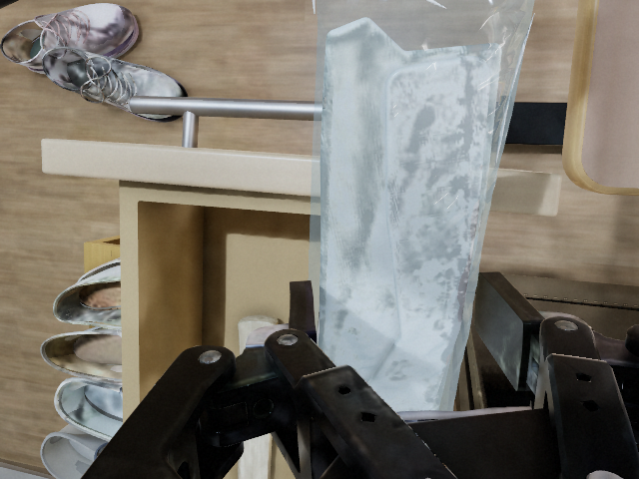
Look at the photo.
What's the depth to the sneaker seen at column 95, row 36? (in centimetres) 107.1 centimetres.
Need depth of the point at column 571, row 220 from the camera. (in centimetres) 96.0 centimetres.
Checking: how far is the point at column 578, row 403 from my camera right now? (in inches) 3.5 inches.
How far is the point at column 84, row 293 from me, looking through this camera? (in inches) 27.2 inches.
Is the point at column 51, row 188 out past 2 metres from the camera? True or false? False.
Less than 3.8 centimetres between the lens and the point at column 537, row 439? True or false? False.
